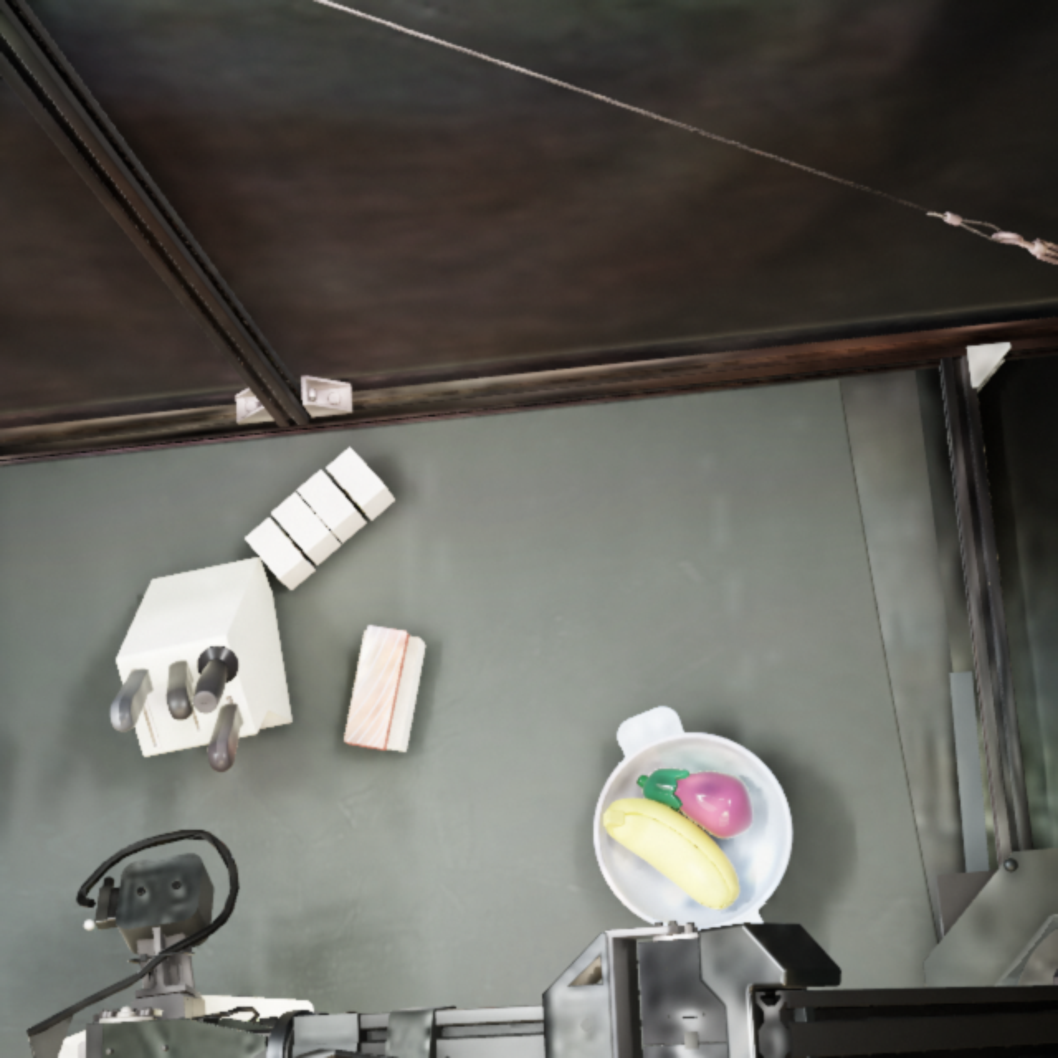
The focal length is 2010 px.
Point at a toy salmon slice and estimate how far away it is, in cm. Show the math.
Position in the image: (376, 653)
Edges: (364, 747), (389, 628)
Apparent size = sqrt((389 - 364)^2 + (747 - 628)^2) = 122 px
True size: about 7.6 cm
Depth = focal length * true size / apparent size = 2010 * 7.6 / 122 = 125.2 cm
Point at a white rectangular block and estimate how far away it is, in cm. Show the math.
Position in the image: (263, 541)
Edges: (257, 527), (302, 580)
Apparent size = sqrt((302 - 257)^2 + (580 - 527)^2) = 70 px
True size: about 4.7 cm
Depth = focal length * true size / apparent size = 2010 * 4.7 / 70 = 135.0 cm
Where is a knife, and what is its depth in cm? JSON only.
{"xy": [222, 743], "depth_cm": 114.6}
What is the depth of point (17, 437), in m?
1.357
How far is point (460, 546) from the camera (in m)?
1.320
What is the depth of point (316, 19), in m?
0.870
